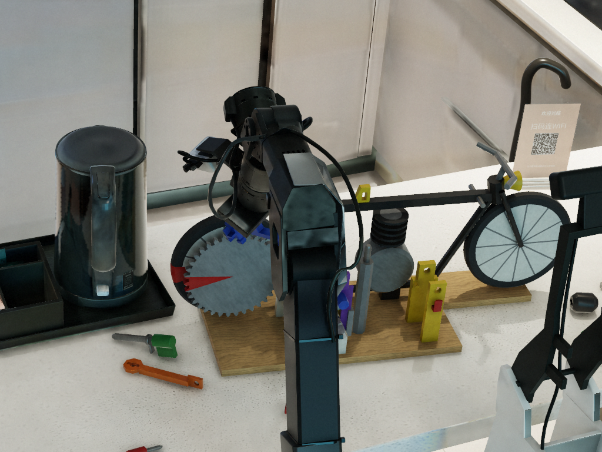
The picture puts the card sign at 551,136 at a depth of 2.58 metres.
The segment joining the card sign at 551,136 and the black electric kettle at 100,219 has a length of 0.91 metres.
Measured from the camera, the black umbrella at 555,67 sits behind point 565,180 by 1.39 metres.
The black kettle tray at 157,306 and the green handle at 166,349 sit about 0.12 metres from each other.
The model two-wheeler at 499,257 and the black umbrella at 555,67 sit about 0.87 metres from each other.
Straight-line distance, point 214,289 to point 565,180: 0.67 metres.
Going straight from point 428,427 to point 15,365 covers 0.60 metres.
